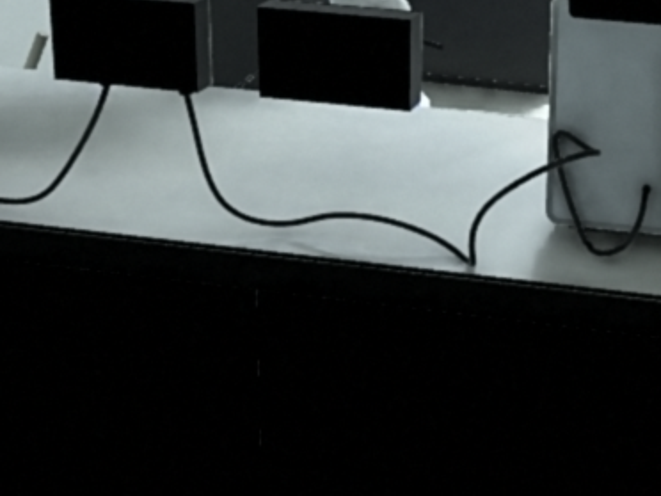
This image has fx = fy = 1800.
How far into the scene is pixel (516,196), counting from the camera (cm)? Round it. About 193 cm from the camera.
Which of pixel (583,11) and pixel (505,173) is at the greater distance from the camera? Pixel (505,173) lies farther out.
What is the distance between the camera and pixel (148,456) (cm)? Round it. Close to 188 cm.
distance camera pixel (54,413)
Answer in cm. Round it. I'd say 190 cm.
